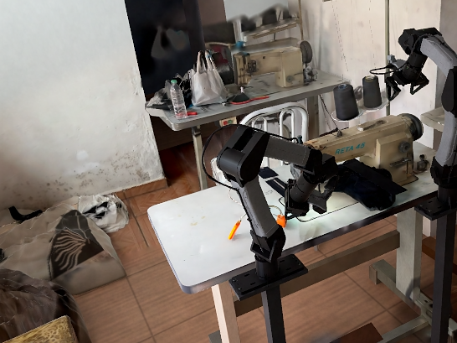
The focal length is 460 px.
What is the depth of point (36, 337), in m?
1.74
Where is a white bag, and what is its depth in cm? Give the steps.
Position in the image: (213, 90)
Endpoints: (199, 52), (211, 104)
Size in the image = sqrt((211 - 199)^2 + (104 - 52)^2) = 53 px
Physical size: about 30.8 cm
Depth = focal length * physical size / size in the image = 460 * 30.8 / 53 = 267.3 cm
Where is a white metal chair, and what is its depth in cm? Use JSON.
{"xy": [254, 114], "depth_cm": 216.9}
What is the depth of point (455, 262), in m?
2.41
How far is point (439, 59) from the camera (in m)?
1.37
